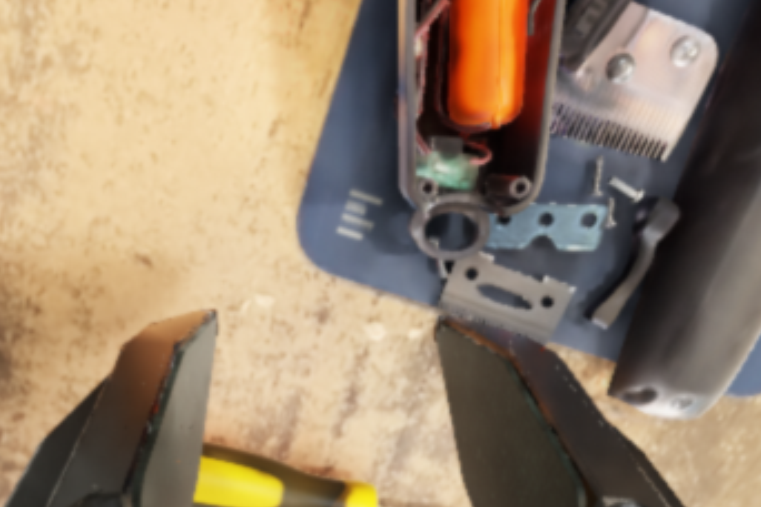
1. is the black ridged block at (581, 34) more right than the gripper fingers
yes
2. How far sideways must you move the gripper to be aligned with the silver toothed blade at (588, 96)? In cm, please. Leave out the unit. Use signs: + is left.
-8.0
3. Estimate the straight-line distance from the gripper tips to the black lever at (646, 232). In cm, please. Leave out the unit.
11.7
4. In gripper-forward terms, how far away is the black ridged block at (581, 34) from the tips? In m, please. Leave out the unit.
0.070
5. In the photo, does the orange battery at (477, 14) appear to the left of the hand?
no
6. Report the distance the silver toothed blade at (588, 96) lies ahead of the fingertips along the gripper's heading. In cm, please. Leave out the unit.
7.2
